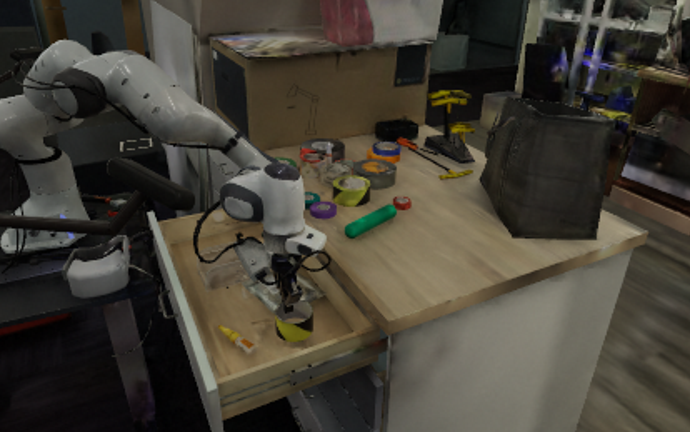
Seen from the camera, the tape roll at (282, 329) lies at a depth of 3.6 feet.
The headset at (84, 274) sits 4.0 feet from the camera.
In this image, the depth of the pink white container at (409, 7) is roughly 6.2 feet.
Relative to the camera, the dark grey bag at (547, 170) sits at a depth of 4.0 feet.
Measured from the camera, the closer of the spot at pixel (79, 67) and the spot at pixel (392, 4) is the spot at pixel (79, 67).
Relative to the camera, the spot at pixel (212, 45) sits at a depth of 6.7 feet.
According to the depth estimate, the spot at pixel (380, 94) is 6.3 feet from the camera.
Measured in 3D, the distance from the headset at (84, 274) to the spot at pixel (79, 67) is 1.6 feet.
